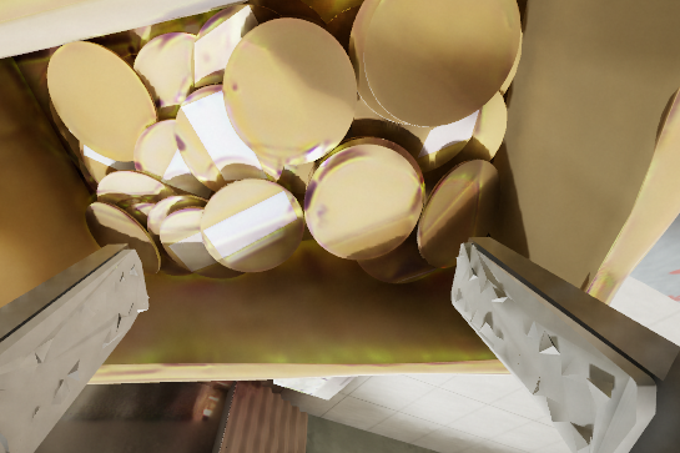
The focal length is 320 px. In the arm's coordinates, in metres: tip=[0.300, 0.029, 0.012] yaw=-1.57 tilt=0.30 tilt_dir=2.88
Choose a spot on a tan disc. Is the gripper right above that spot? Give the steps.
Tan disc: at (374, 189)
Spot straight below the gripper: (316, 130)
Offset right in the image ≈ 0.028 m
Offset up in the image ≈ -0.026 m
Image right, in the arm's axes = (cos(yaw), sin(yaw)) = (cos(-1.57), sin(-1.57)) = (0.001, -1.000)
Image up, in the arm's axes = (-sin(yaw), cos(yaw)) = (1.000, 0.001)
Move = offset right × image right + offset up × image up = 0.028 × (0.001, -1.000) + (-0.026) × (1.000, 0.001) = (-0.026, -0.028) m
Goal = tip + move = (0.300, 0.029) + (-0.026, -0.028) = (0.274, 0.001) m
Length of the move = √((-0.026)² + (-0.028)²) = 0.038 m
Lined up (within 0.02 m)? 0.038 ≥ 0.02, so no
